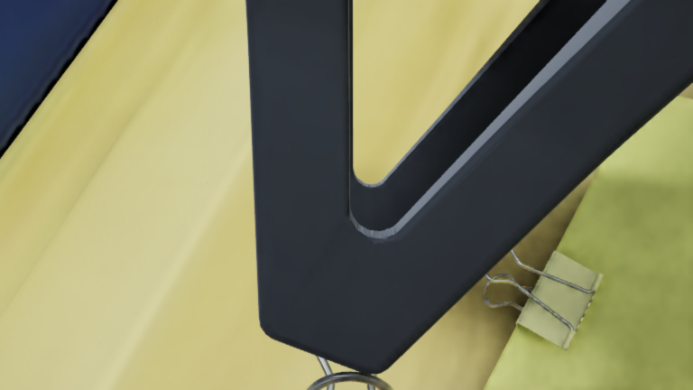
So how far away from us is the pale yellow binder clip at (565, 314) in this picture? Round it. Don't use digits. Twenty-four centimetres
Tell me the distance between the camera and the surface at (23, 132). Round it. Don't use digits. Thirty-nine centimetres
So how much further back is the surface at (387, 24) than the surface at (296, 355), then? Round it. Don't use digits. Eight centimetres
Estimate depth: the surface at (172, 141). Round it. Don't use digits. Thirty-five centimetres
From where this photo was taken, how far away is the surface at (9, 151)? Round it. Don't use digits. Thirty-nine centimetres
